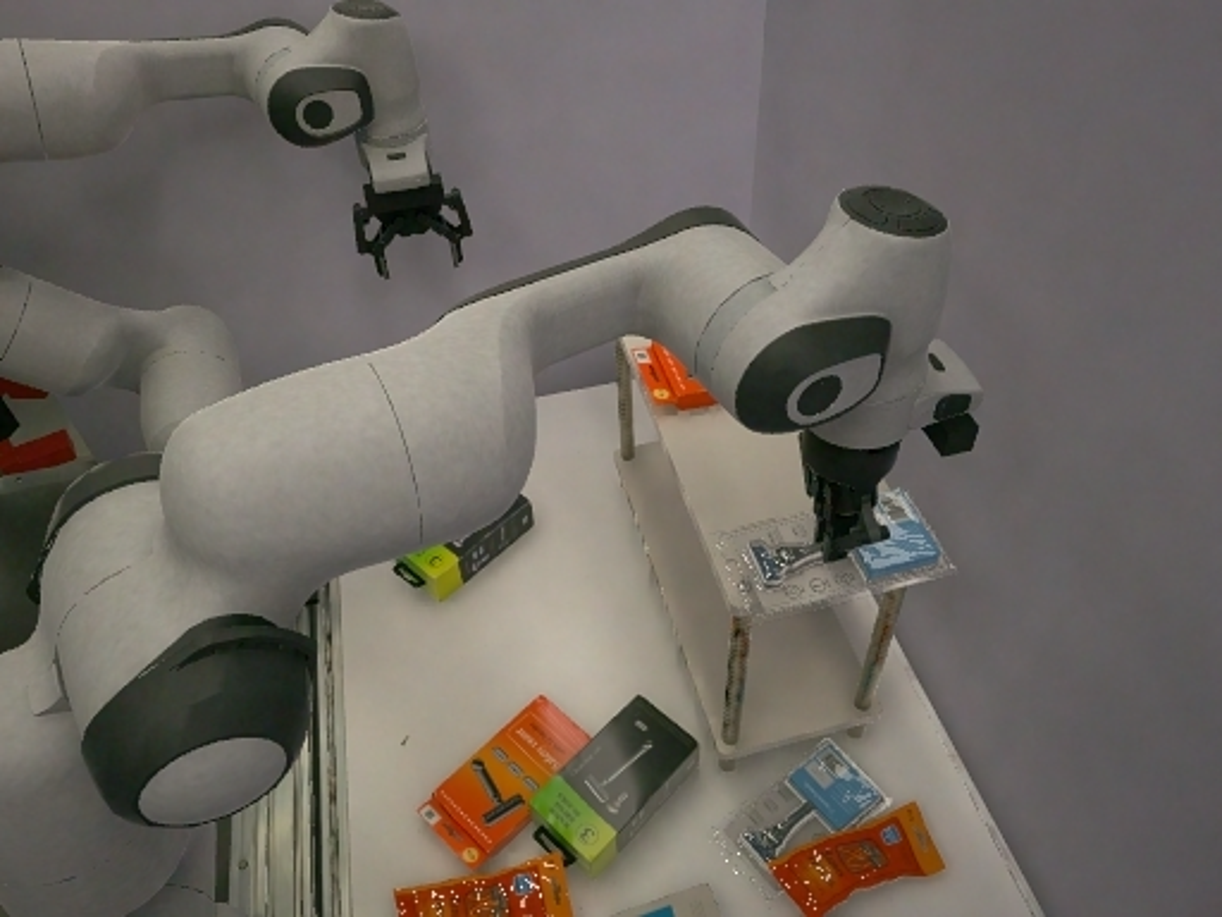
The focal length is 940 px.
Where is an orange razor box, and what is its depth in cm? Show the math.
Pixel: (504, 770)
Endpoints: (445, 842), (568, 719)
Size in pixels = √((568 - 445)² + (842 - 719)²) = 174 px
Physical size ≈ 19.6 cm
Depth = focal length · physical size / size in pixels = 940 · 19.6 / 174 = 105.9 cm
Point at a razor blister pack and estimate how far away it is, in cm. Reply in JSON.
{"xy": [779, 571], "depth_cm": 81.3}
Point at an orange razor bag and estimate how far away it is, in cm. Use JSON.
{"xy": [838, 853], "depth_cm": 101.1}
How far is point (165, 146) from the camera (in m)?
1.193
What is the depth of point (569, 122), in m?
1.300
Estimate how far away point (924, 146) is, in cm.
93.4
